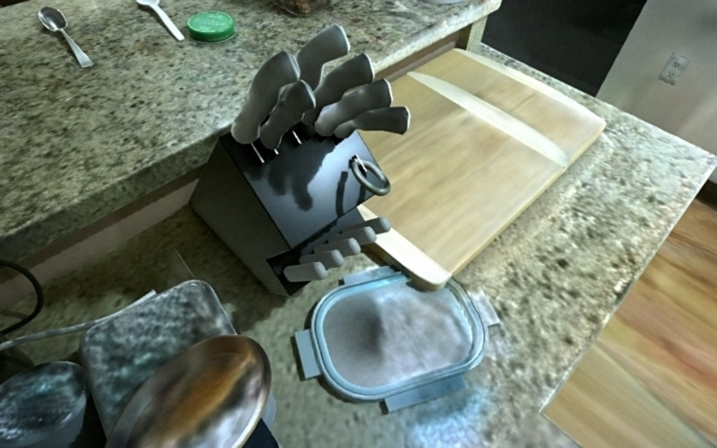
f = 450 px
Verify: the knife near (287, 118) has smaller depth from the camera than the scissors near (357, 165).
=> Yes.
Give me the depth of the green lid near (212, 34). Report lengths in inches.
=> 26.3 inches.
How far do you reckon the green lid near (212, 34) is from pixel (473, 253), in inches?
=> 19.5 inches.
What distance separates pixel (132, 271) from the camera, in inches?
=> 21.5 inches.
Report the point-to-point distance between the knife near (287, 118) and the scissors near (357, 165). Report lengths in inches.
=> 3.8 inches.
From where this photo was taken, how far away is pixel (470, 371), in inches?
=> 19.1 inches.
Is pixel (403, 341) nearer to the camera than pixel (414, 131), or the other way round?
=> Pixel (403, 341).
